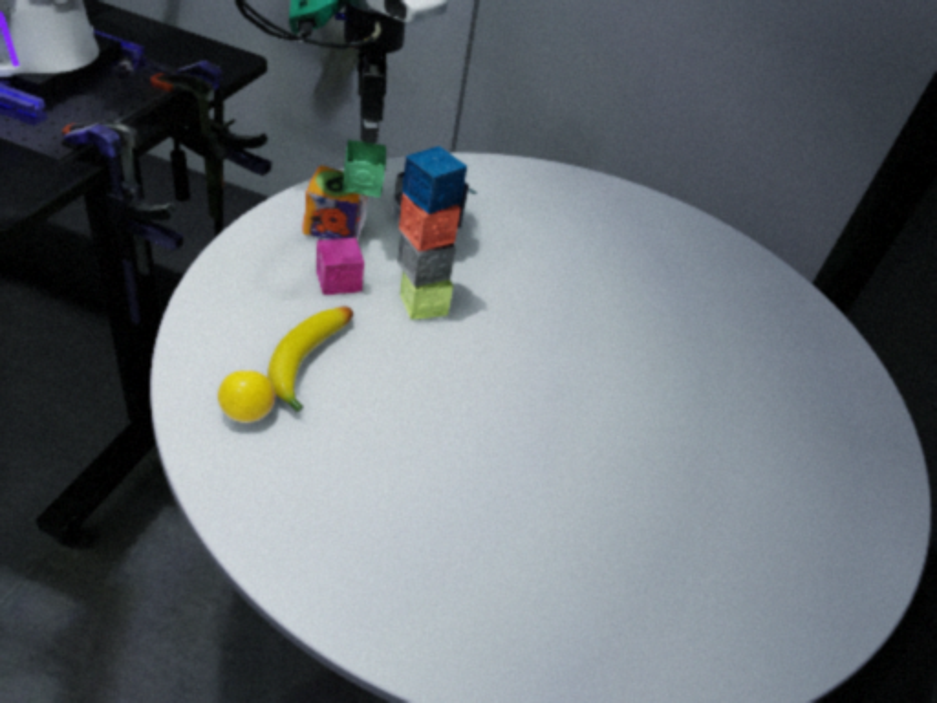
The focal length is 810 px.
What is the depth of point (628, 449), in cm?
97.2
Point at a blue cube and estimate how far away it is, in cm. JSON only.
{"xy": [434, 193], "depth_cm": 96.2}
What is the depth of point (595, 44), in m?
1.84
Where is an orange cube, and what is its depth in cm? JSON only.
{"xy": [414, 216], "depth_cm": 99.8}
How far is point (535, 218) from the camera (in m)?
1.30
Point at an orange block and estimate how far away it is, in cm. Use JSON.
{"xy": [321, 222], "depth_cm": 114.3}
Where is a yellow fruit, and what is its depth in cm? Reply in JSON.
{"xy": [249, 390], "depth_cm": 87.8}
